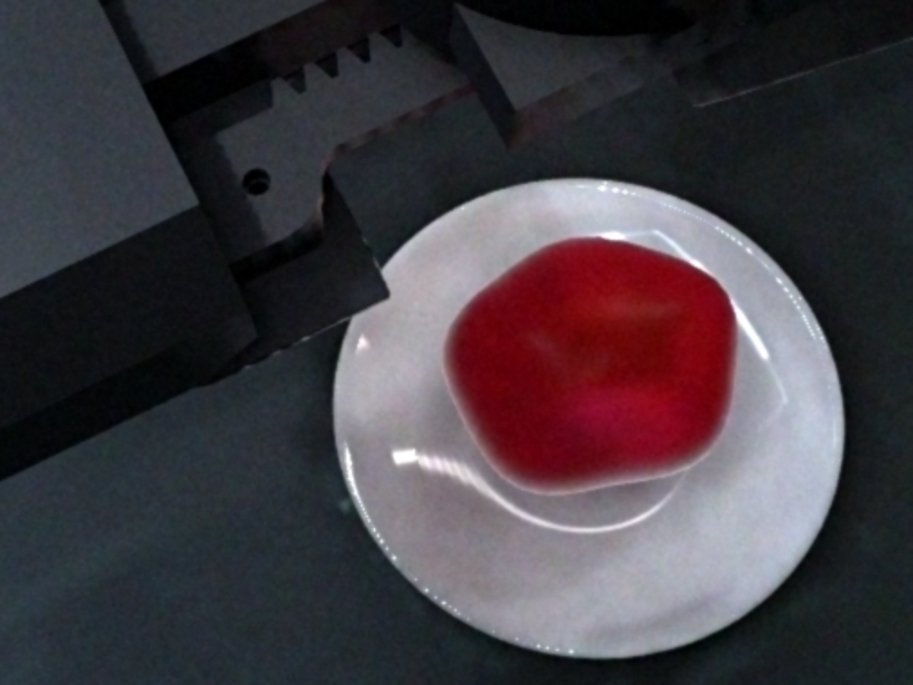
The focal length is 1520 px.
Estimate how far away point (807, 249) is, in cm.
32.1
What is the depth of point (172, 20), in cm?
15.9
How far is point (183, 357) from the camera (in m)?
0.158
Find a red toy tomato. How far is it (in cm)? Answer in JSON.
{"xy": [592, 386], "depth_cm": 26.2}
